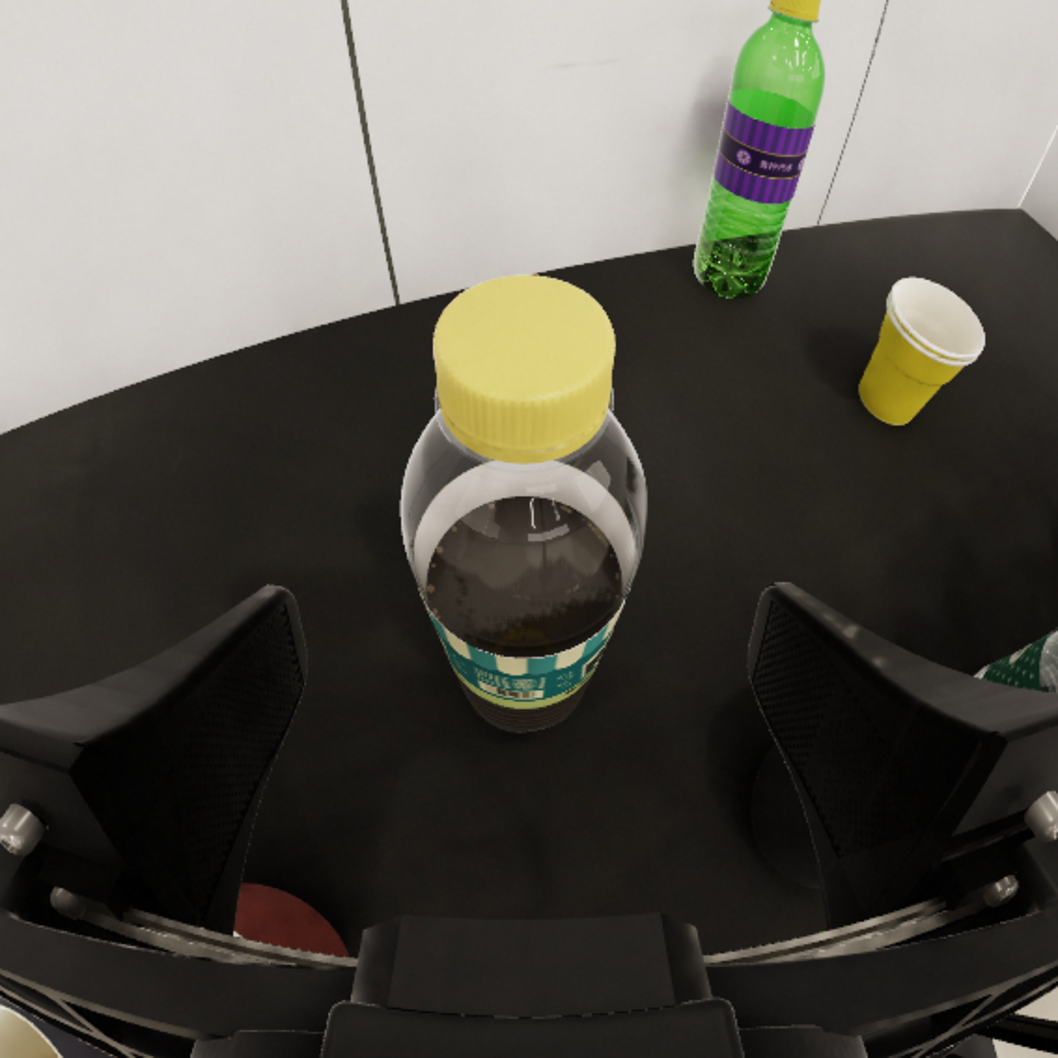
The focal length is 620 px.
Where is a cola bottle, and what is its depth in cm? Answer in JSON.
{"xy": [471, 532], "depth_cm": 11.7}
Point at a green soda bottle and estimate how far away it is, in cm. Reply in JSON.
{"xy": [752, 161], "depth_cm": 35.4}
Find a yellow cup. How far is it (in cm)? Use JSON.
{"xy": [904, 370], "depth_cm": 34.4}
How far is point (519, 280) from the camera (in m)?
0.106
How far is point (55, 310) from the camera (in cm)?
33.9
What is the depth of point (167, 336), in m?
0.398
